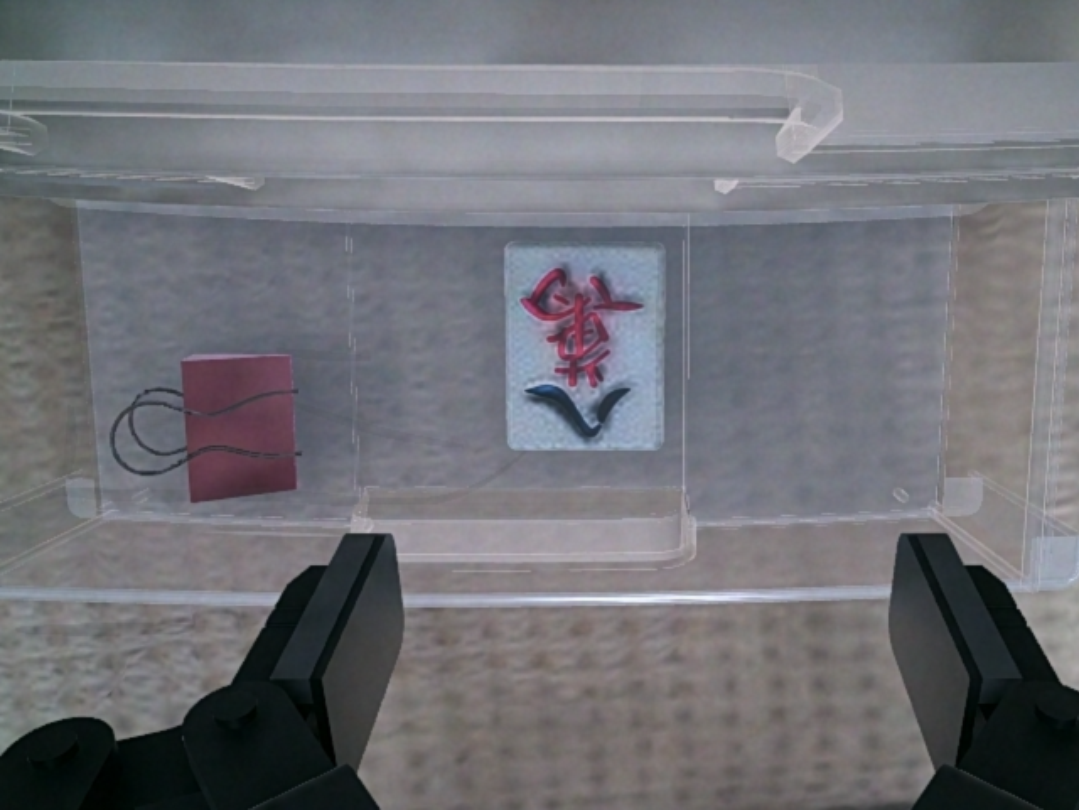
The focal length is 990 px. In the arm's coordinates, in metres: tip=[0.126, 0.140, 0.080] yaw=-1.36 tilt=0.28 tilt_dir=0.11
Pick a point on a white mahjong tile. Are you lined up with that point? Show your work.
White mahjong tile: pixel (599, 348)
Where the gripper would land: (639, 481)
Offset right in the picture ≈ -0.008 m
Offset up in the picture ≈ 0.032 m
Picture right, in the arm's axes = (cos(yaw), sin(yaw)) = (cos(-1.36), sin(-1.36)) = (0.209, -0.978)
Picture up, in the arm's axes = (-sin(yaw), cos(yaw)) = (0.978, 0.209)
Move = offset right · picture right + offset up · picture up = -0.008 · (0.209, -0.978) + 0.032 · (0.978, 0.209) = (0.030, 0.015) m
Target = tip + move = (0.126, 0.140) + (0.030, 0.015) = (0.156, 0.155) m
Distance to move = √(0.030² + 0.015²) = 0.034 m
Lined up (within 0.02 m)? 0.034 ≥ 0.02, so no
